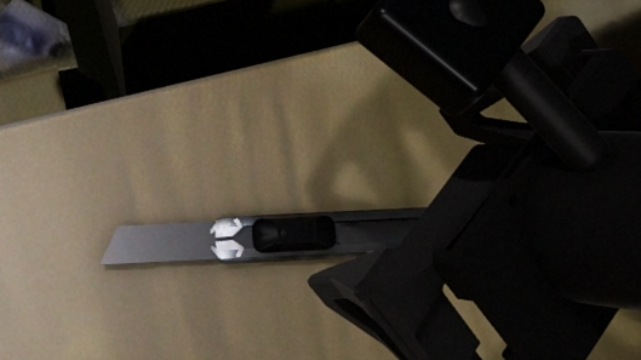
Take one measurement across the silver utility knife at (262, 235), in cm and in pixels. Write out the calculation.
Actual size ≈ 2.2 cm
Endpoints: (261, 214), (264, 261)
Size in the image = √((264 − 261)² + (261 − 214)²) = 47 px
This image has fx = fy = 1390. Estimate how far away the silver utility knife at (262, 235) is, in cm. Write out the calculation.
Distance = focal length × actual size ÷ size in the image = 1390 × 2.2 ÷ 47 = 65.1 cm
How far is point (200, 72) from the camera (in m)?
1.353
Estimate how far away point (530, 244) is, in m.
0.448
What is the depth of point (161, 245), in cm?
64.7
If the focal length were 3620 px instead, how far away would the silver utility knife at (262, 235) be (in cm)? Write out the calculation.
Distance = focal length × actual size ÷ size in the image = 3620 × 2.2 ÷ 47 = 169.4 cm
